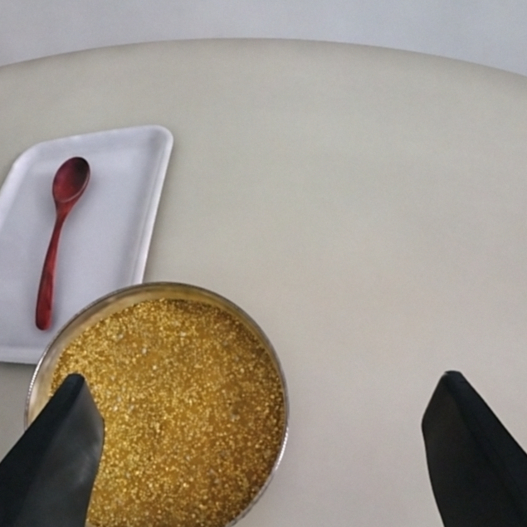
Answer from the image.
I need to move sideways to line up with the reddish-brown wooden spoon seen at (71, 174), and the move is 0.19 m left.
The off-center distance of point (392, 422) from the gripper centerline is 0.09 m right.
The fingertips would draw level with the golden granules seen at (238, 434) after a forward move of 0.06 m.
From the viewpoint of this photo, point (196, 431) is 0.21 m away.
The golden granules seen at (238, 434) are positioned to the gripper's left.
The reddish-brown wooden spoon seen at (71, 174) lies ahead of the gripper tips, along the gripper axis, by 0.31 m.
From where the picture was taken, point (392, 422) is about 0.26 m away.
